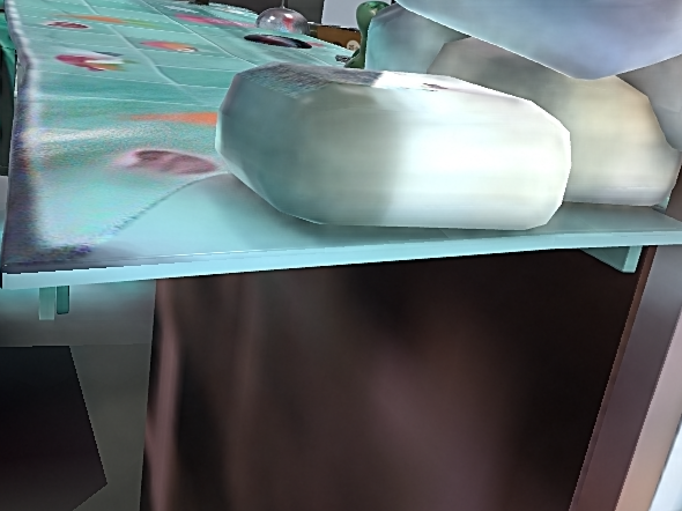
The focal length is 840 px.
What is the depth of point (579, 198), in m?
0.417
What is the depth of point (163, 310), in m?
1.511
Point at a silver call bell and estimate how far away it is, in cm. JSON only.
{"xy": [278, 21], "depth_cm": 95.8}
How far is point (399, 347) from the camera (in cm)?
70.6
